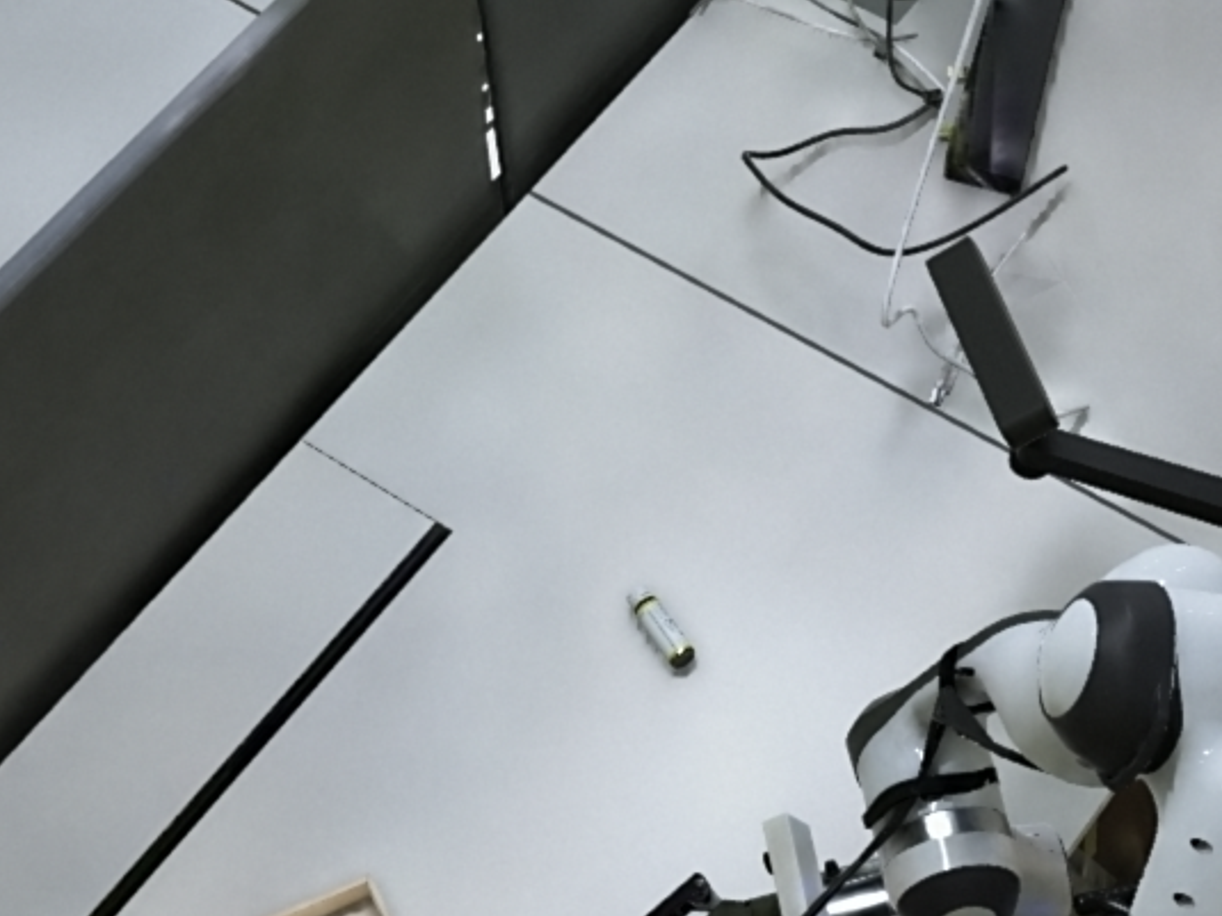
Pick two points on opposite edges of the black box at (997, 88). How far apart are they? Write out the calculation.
True size ≈ 7.2 cm
Endpoints: (966, 81), (1041, 98)
Size in the image = √((1041 − 966)² + (98 − 81)²) = 77 px
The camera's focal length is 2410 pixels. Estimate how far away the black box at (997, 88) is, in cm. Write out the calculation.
Depth = focal length × true size ÷ size in the image = 2410 × 7.2 ÷ 77 = 225.4 cm
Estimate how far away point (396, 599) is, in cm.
208.6
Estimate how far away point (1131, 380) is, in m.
2.135
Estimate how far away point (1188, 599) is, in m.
1.317
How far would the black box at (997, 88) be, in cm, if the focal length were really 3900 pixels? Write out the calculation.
Depth = focal length × true size ÷ size in the image = 3900 × 7.2 ÷ 77 = 364.7 cm
